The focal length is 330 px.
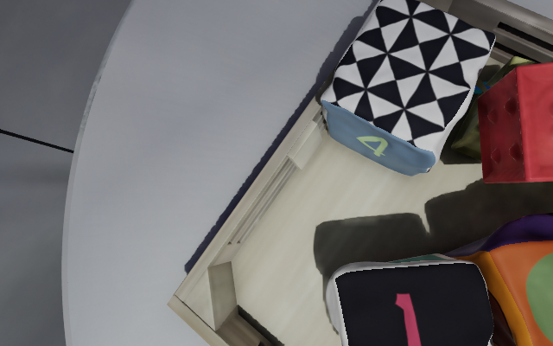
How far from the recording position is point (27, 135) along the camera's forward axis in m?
0.637

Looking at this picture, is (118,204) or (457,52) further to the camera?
(118,204)

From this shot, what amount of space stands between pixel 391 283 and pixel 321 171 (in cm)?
11.6

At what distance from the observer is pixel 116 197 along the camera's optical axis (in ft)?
1.035

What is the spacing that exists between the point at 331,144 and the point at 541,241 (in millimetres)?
151

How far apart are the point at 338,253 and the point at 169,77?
22.7cm

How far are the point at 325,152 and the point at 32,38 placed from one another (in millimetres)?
564

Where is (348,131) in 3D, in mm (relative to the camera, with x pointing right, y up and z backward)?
(50, 29, -232)

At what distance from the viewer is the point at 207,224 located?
291 mm

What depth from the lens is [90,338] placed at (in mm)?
297

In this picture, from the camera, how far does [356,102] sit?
0.195m

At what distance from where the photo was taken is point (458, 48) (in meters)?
0.189

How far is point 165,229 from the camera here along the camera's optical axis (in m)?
0.299

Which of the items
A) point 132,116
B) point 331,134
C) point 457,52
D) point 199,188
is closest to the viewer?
point 457,52

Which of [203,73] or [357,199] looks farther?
[203,73]

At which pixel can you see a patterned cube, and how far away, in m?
(385, 111), 0.191 m

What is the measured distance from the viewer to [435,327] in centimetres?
16.9

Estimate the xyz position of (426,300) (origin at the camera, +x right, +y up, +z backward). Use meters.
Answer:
(0.077, -0.066, -0.172)
